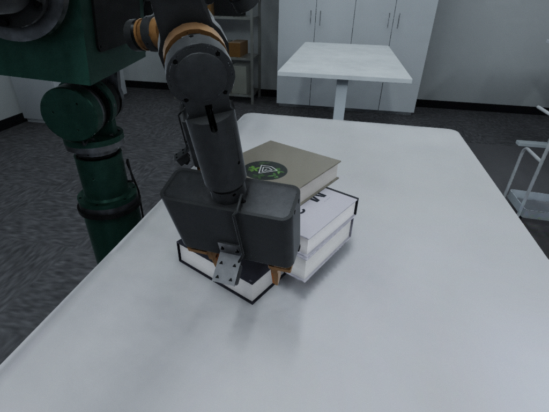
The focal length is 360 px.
As far as I can tell, the white lettered book at column 317, row 229 is 0.526 m from the camera.
The picture cover book at column 304, row 270 and the spot at column 117, row 37 are 0.552 m apart.
In this image, the depth of the picture cover book at column 304, row 270 is roughly 0.538 m.
Of the pair the spot at column 117, row 37 and the spot at column 417, row 363, the one farther out is the spot at column 117, row 37.
The spot at column 14, row 26 lies at roughly 0.511 m from the camera.
The camera is separated from the spot at column 513, row 235 by 0.744 m.
Of the spot at column 73, row 248 and the spot at column 59, row 7, the shallower in depth is the spot at column 59, row 7.
